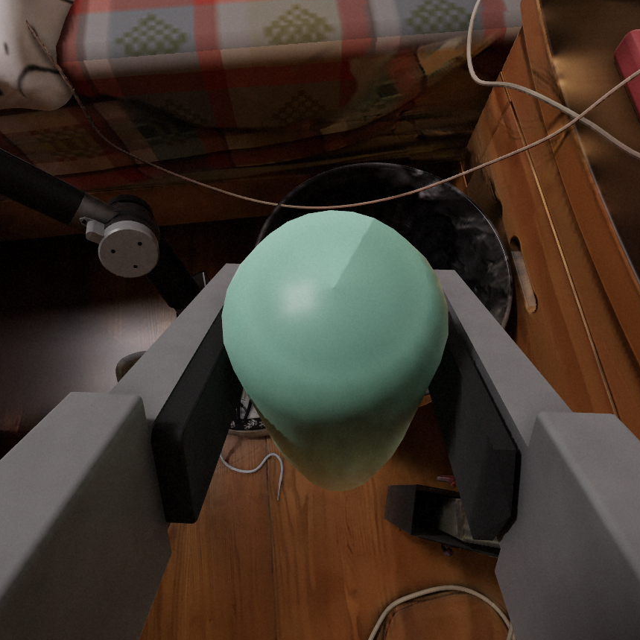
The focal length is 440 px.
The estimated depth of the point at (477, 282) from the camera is 51.3 cm.
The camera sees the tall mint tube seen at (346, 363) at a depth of 4.2 cm.
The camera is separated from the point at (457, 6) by 44.8 cm.
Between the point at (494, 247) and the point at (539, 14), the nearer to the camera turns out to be the point at (539, 14).
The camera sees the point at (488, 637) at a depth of 61.6 cm.
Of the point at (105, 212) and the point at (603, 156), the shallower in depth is the point at (603, 156).
